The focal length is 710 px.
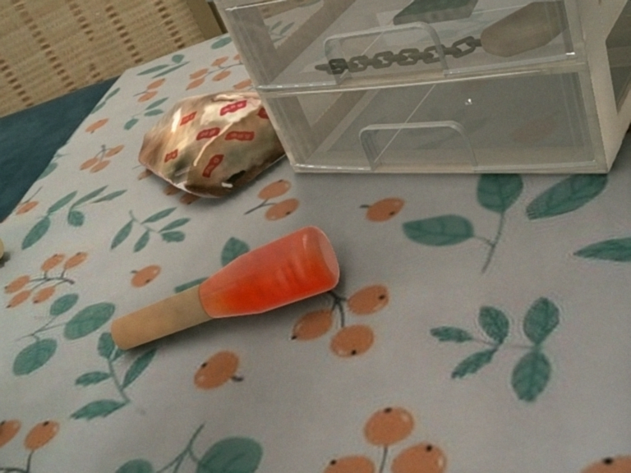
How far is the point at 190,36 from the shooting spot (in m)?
1.01

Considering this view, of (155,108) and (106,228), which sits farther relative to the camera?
(155,108)

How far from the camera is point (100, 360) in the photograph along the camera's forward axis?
40.1 centimetres

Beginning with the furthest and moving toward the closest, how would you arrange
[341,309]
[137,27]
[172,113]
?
[137,27], [172,113], [341,309]

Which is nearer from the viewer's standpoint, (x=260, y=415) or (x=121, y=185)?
(x=260, y=415)

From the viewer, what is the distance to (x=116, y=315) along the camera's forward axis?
432 millimetres

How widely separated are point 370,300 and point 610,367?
121 millimetres

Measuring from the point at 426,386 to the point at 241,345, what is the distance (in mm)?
109

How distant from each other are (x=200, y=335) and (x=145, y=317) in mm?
32

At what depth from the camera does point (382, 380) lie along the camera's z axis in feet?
1.01

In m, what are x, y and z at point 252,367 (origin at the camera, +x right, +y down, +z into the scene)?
(-0.031, 0.064, 0.347)

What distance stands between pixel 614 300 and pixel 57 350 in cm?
31.2

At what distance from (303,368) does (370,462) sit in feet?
0.22

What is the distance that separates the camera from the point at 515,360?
11.35 inches

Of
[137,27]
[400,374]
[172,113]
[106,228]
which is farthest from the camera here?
[137,27]

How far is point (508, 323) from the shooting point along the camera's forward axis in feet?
1.00

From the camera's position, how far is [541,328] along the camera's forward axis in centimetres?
29.7

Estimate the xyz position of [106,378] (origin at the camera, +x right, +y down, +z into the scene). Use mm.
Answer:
(-114, 77, 386)

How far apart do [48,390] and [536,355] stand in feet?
0.87

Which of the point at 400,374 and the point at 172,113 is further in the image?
the point at 172,113

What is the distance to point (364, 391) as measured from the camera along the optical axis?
30.7 cm

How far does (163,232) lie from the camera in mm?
493

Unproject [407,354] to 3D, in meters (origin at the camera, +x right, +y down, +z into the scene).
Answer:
(0.041, 0.052, 0.314)
